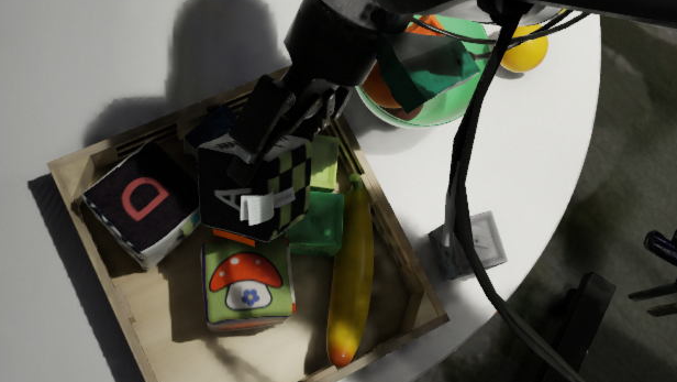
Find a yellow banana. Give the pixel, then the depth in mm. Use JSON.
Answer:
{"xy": [347, 261], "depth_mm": 765}

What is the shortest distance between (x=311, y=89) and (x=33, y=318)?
35.3 cm

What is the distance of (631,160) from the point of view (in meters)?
1.753

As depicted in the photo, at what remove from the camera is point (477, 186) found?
2.796 feet

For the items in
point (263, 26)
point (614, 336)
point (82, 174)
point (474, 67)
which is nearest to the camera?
point (474, 67)

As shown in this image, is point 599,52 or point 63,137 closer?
point 63,137

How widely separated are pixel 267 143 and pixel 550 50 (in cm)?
44.4

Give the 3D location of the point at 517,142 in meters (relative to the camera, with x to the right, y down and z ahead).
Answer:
(0.203, -0.055, 0.875)

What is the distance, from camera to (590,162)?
1.731 m

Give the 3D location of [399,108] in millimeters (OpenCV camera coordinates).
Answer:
(63, -86, 802)

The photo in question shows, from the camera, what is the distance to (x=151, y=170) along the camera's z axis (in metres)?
0.704

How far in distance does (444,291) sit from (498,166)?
15.6cm

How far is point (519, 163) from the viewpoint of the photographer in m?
0.869

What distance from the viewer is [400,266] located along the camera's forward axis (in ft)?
2.624

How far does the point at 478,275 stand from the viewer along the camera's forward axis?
48.7 centimetres

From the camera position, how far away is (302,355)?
766 millimetres

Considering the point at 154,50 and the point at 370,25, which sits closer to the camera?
the point at 370,25

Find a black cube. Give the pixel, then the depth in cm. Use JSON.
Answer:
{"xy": [151, 200], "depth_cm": 69.5}

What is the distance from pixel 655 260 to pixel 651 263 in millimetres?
14
